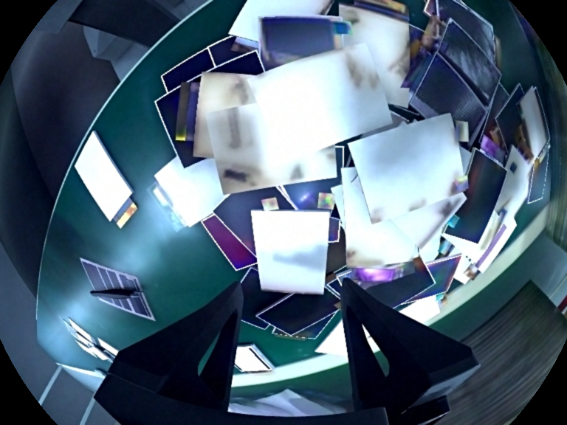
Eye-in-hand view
* **the display panel at column 520, row 172 depth (from camera):** 95mm
* **the white panel at column 286, row 239 camera depth:** 126mm
* **which nearer point column 256, row 55 or point column 94, row 249:** Point column 256, row 55
* **estimated depth of point column 500, row 185:** 98mm
* **viewer distance to point column 121, row 291:** 174mm
* **point column 393, row 242 behind point column 306, row 82 (depth):** 31mm
